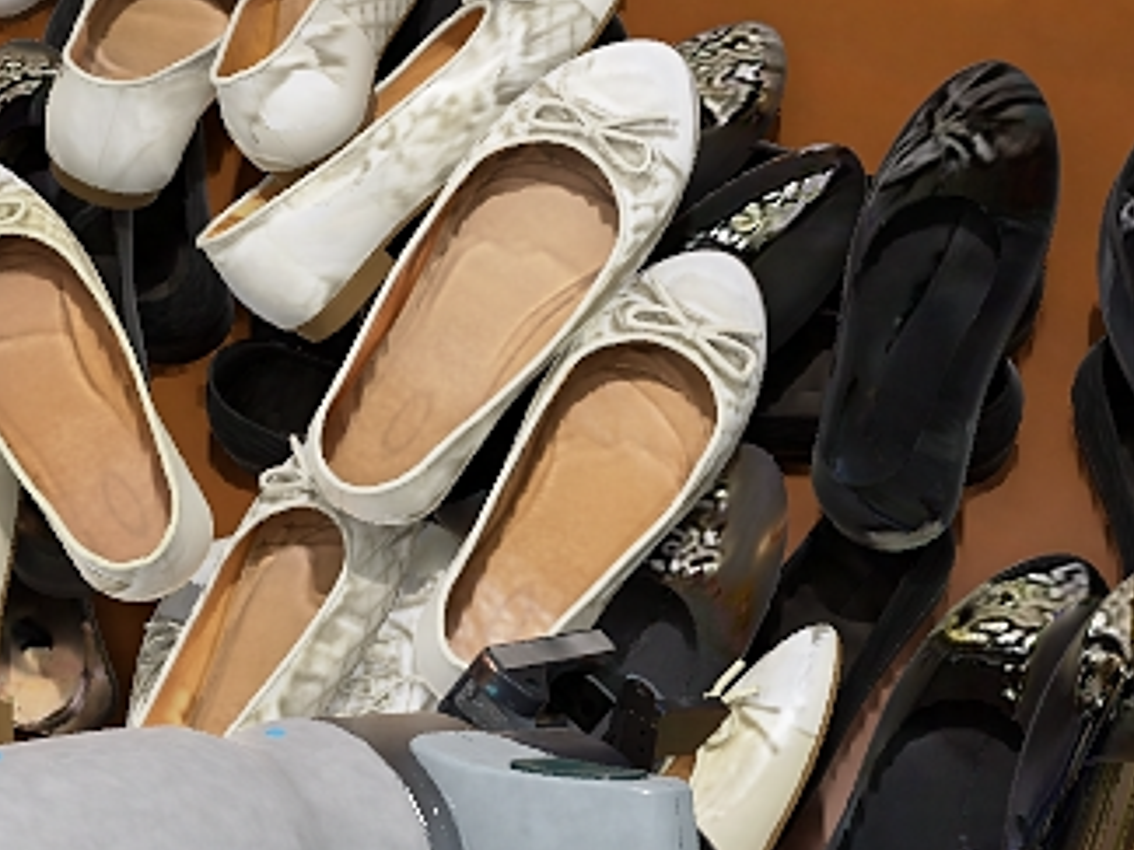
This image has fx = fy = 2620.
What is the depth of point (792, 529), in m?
1.200
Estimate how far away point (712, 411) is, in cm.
112.6
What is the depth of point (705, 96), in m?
1.235
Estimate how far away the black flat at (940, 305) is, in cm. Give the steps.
Actual span: about 7.7 cm
Edge pixels: (847, 273), (1014, 331)
Span in the image = sqrt((1014 - 847)^2 + (331 - 273)^2) = 177 px
Depth = focal length * actual span / span in the image = 2620 * 7.7 / 177 = 114.0 cm
